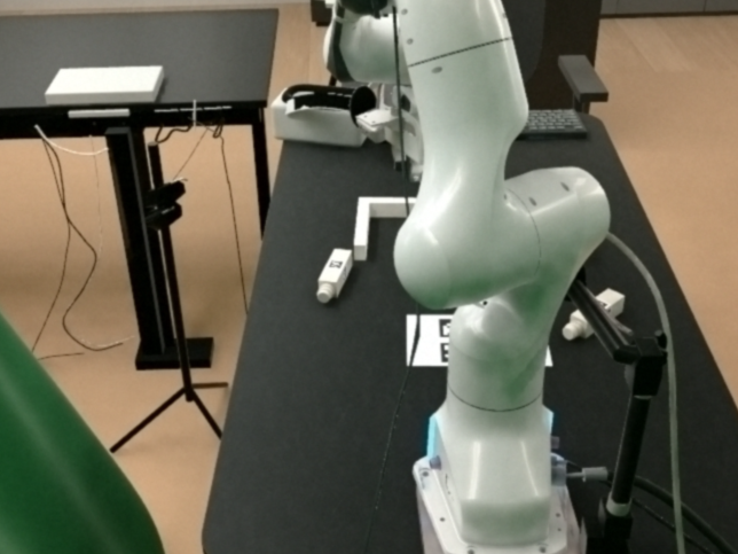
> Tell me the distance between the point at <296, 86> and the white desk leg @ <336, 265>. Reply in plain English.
Approximately 0.62 m.
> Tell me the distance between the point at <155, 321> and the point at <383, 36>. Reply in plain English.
Approximately 1.37 m.
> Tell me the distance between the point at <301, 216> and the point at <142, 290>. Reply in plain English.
Approximately 0.85 m.
